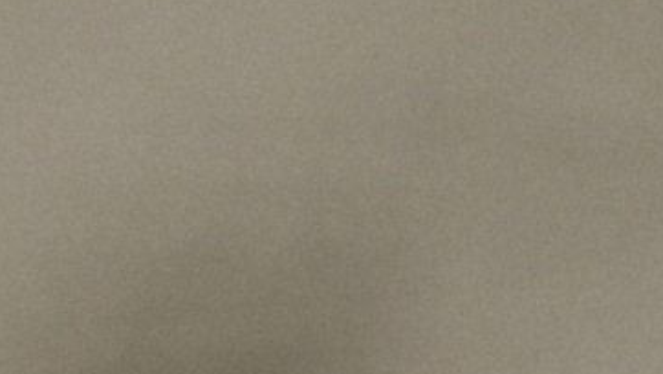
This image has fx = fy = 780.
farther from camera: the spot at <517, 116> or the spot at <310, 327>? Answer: The spot at <517, 116>.
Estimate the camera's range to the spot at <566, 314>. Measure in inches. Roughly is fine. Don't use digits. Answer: Ten inches.
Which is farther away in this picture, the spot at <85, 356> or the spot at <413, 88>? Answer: The spot at <413, 88>.
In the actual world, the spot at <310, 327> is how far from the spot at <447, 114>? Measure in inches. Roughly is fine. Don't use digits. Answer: Four inches.
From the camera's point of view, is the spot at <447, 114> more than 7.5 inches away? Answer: Yes.
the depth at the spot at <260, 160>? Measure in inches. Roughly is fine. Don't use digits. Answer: Eleven inches.
